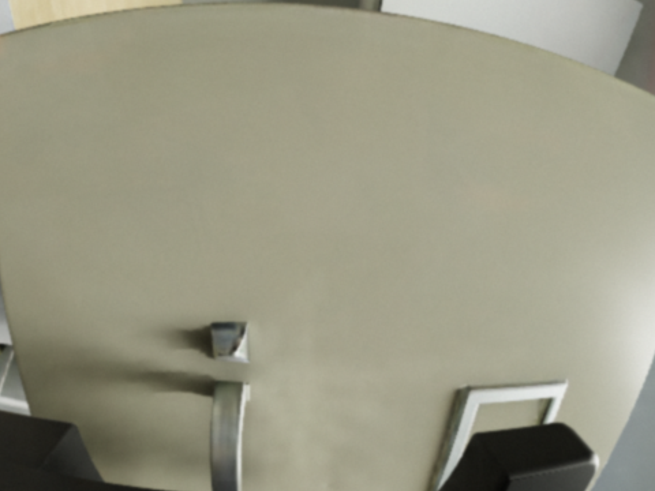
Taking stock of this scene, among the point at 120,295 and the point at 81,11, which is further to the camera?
the point at 81,11

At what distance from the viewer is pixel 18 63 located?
0.335 ft

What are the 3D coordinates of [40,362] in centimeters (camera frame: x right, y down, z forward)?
(-11.2, 4.4, 12.6)

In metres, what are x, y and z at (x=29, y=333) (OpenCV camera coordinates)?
(-0.113, 0.032, 0.123)

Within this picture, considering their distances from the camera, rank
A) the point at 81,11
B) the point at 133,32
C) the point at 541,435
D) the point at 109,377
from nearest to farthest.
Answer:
the point at 541,435, the point at 133,32, the point at 109,377, the point at 81,11

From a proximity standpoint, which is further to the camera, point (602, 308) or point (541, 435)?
point (602, 308)

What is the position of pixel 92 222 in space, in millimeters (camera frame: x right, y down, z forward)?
(-77, -9, 118)

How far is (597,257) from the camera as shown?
14.3 cm

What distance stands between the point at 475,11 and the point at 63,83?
3.453 ft

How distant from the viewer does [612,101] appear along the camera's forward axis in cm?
12.9

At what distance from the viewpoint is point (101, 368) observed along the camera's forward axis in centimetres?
13.0

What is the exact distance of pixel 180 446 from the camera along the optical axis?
0.463 feet

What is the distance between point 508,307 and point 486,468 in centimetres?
10.5

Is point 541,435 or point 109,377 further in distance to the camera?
point 109,377

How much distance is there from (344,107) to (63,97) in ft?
0.30

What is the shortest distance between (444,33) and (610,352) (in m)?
0.15

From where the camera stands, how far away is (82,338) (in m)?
0.13

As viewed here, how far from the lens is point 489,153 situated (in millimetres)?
128

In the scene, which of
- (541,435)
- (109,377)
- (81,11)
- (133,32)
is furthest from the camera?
(81,11)

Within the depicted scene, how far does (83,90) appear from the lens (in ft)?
0.36

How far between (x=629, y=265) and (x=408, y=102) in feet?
0.40

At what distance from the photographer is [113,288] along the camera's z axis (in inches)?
4.89

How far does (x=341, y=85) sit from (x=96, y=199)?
8.6 cm
